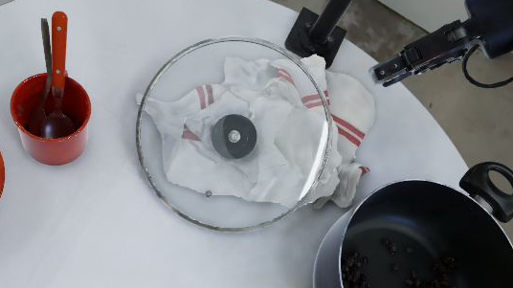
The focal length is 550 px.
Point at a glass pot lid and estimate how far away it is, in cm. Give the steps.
Pixel: (251, 167)
Edges: (135, 133), (332, 133)
Span in pixels = 332 - 135 = 197 px
Actual span ≈ 24.9 cm
Distance = focal length * actual span / span in pixels = 550 * 24.9 / 197 = 69.5 cm
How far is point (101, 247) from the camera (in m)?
0.668
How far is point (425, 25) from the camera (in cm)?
189.4
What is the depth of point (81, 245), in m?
0.663
